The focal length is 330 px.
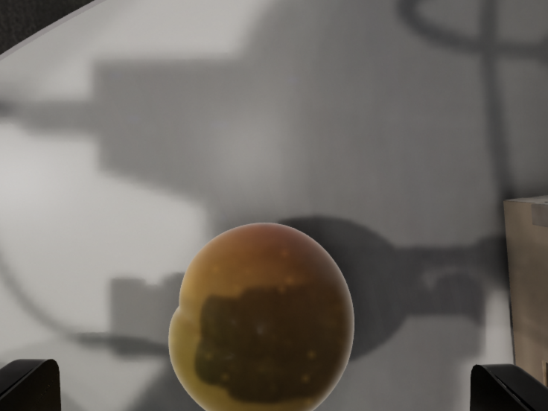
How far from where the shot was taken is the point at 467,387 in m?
0.14

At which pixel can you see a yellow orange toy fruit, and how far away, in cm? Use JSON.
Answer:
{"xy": [255, 351], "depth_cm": 8.2}

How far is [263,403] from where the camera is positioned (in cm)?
8.3

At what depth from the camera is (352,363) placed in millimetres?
140

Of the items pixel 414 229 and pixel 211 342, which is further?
pixel 414 229

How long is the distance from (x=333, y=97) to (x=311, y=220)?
0.162 ft

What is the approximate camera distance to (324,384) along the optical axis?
0.287 ft

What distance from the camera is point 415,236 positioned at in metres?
0.14

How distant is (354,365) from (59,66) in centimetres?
16.9

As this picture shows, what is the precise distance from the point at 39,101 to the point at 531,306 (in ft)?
0.67

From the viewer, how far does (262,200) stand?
0.13 meters

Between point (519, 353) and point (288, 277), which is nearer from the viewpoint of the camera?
point (288, 277)

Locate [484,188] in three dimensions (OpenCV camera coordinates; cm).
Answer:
(8.5, -0.7, 13.4)

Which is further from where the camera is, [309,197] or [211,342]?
[309,197]

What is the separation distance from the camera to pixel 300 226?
0.14 m

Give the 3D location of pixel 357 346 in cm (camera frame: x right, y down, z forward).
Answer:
(3.5, 5.9, 13.9)

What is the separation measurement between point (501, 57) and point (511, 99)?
0.65 inches

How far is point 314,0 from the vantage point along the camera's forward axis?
0.13 metres
